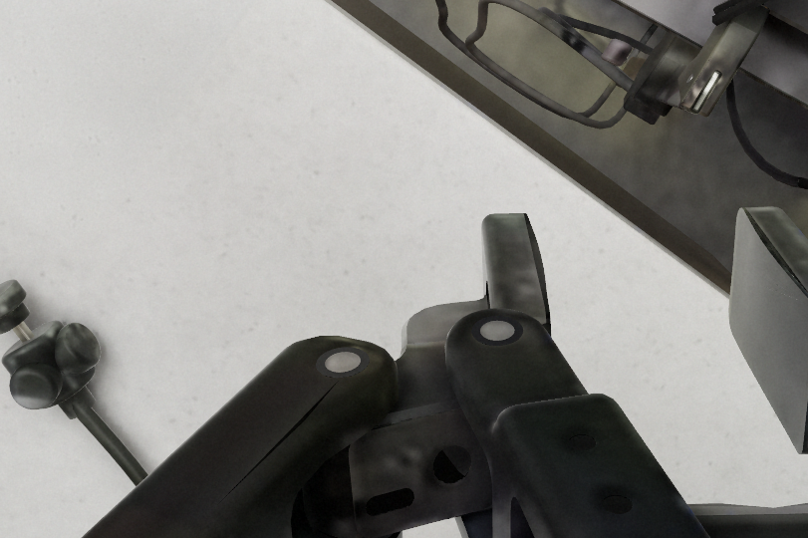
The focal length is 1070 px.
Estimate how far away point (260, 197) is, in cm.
52.7
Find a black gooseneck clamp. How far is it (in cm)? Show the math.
Location: (68, 366)
Opposite edges: (46, 408), (95, 337)
Apparent size = √((95 − 46)² + (408 − 337)²) = 86 px
True size ≈ 4.0 cm
Distance = focal length × true size / apparent size = 1070 × 4.0 / 86 = 49.8 cm
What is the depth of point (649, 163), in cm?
137.8
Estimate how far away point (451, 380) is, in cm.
12.2
